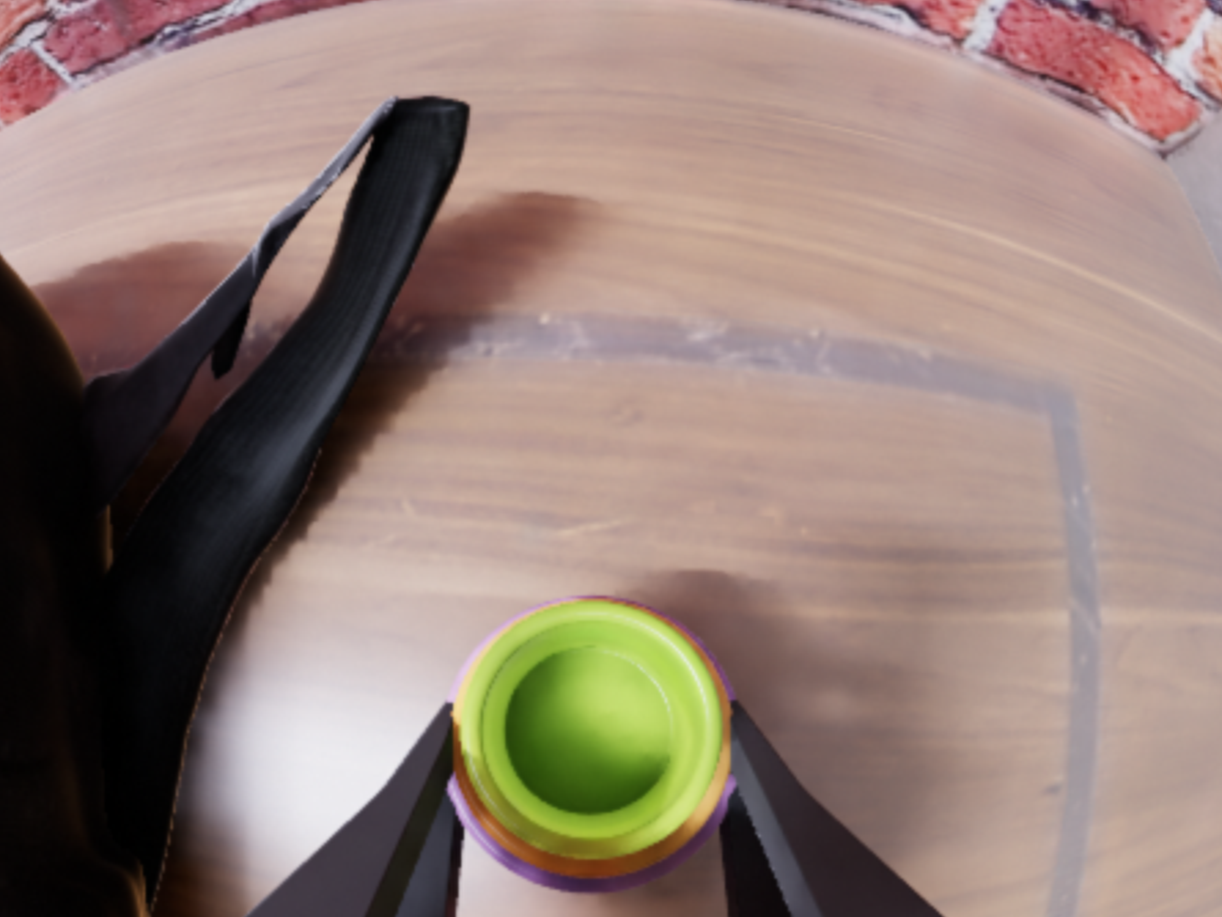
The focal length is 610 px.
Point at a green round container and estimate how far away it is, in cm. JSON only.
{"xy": [613, 770], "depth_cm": 14.0}
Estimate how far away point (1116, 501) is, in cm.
19.2
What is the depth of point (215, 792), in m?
0.17
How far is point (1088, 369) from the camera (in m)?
0.20
